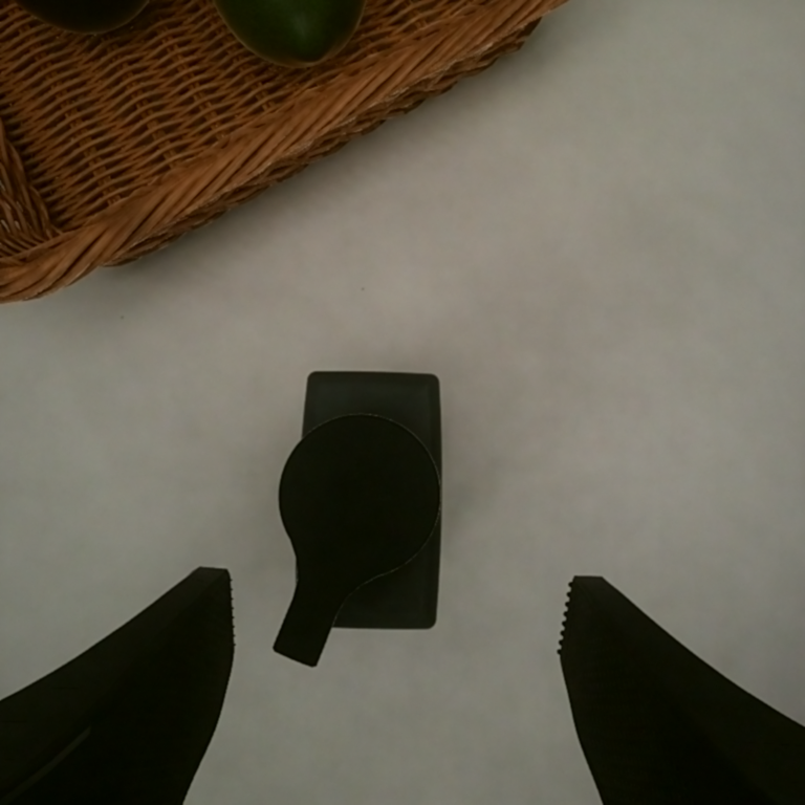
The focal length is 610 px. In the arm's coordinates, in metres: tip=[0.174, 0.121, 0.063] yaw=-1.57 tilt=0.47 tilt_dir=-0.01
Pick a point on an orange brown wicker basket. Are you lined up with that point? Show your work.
Orange brown wicker basket: at (374, 88)
Spot straight below the gripper: (399, 591)
Offset right in the picture: about -0.011 m
Offset up in the picture: about 0.151 m
Picture right, in the arm's axes = (cos(yaw), sin(yaw)) = (cos(-1.57), sin(-1.57)) = (0.001, -1.000)
Picture up, in the arm's axes = (-sin(yaw), cos(yaw)) = (1.000, 0.001)
Move = offset right * picture right + offset up * picture up = -0.011 * (0.001, -1.000) + 0.151 * (1.000, 0.001) = (0.151, 0.011) m
Goal = tip + move = (0.174, 0.121) + (0.151, 0.011) = (0.325, 0.132) m
Length of the move = sqrt(0.151^2 + 0.011^2) = 0.151 m
Lined up (within 0.02 m)? 0.151 >= 0.02, so no
